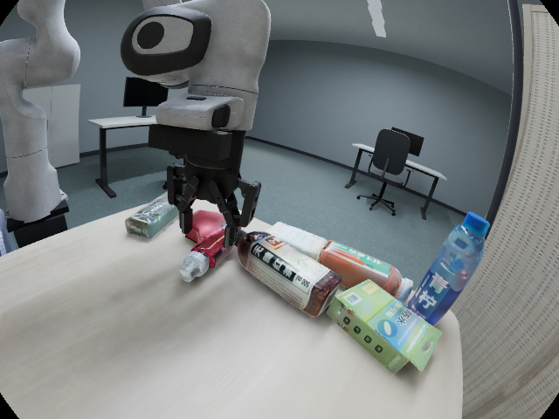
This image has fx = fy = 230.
Which is the more distant of the blue drink bottle seen at 460,242 and the surface at 80,345? blue drink bottle seen at 460,242
Compute the depth of the rectangular box seen at 155,215 in camera coordinates. I need it in cm. 39.4
What distance separates the blue drink bottle seen at 460,242 from the dark brown bottle seen at 300,274 in cm? 22.9
What distance is the surface at 383,388 from the camera at in cm? 19.7
What's the length of the vector from the surface at 186,344 to the light green box seen at 383,339 in cm? 23.4
Please compute the straight-line distance between the surface at 392,390 and the rectangular box seen at 155,215. I need it in cm. 47.0
What's the z-distance of the light green box seen at 383,339 from the camera in cm? 22.9
Depth to the dark brown bottle seen at 300,274, please. I need it in cm. 29.3
